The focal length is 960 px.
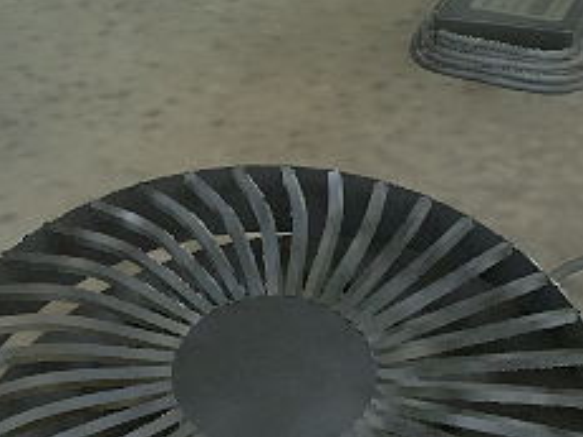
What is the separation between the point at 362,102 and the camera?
0.547 m

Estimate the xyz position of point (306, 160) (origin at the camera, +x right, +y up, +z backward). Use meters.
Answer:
(0.008, 0.030, -0.506)

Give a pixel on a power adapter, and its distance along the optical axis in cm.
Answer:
(485, 1), 56.7 cm

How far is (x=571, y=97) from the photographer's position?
0.532m

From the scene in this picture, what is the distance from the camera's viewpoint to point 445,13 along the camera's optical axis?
55.9 centimetres

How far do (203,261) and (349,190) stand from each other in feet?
0.196

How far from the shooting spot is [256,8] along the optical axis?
651 mm

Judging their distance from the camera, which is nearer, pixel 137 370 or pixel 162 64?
pixel 137 370

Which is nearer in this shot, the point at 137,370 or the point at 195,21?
the point at 137,370

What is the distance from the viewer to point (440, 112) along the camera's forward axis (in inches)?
20.92

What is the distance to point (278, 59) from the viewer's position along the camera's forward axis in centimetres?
59.4

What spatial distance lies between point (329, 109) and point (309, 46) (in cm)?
7.6

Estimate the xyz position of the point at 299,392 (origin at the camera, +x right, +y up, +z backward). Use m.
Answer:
(0.002, -0.047, -0.261)

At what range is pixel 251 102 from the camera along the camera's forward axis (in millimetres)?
557

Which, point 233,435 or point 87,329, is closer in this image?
point 233,435

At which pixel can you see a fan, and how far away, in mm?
(349, 407), 259 mm

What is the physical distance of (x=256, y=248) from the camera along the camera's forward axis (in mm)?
360

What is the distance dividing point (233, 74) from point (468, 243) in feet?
0.931

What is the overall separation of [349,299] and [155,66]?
0.348 m
